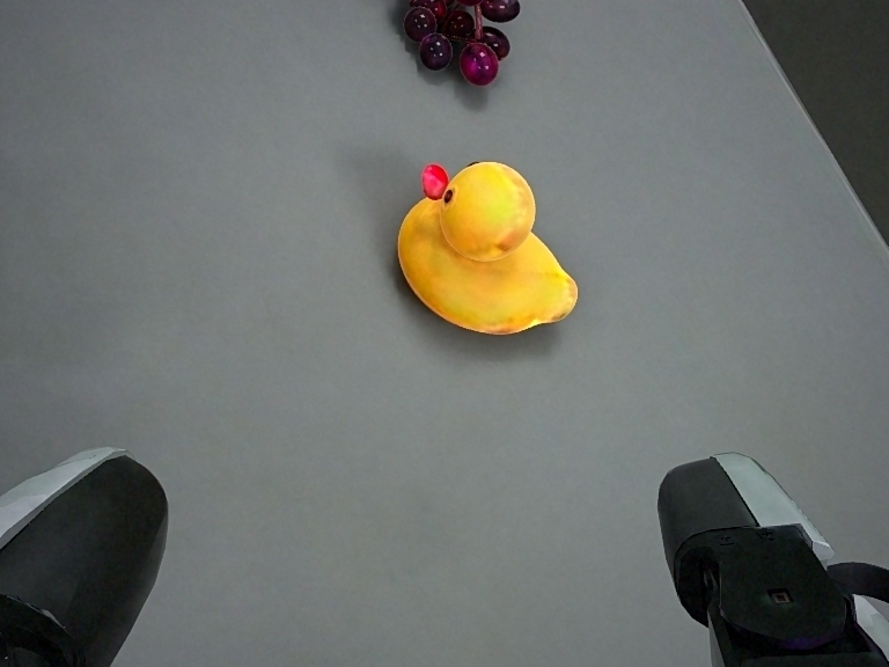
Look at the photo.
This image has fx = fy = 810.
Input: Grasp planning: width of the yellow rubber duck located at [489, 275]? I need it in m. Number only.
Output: 0.061
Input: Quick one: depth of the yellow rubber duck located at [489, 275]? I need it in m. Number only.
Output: 0.347
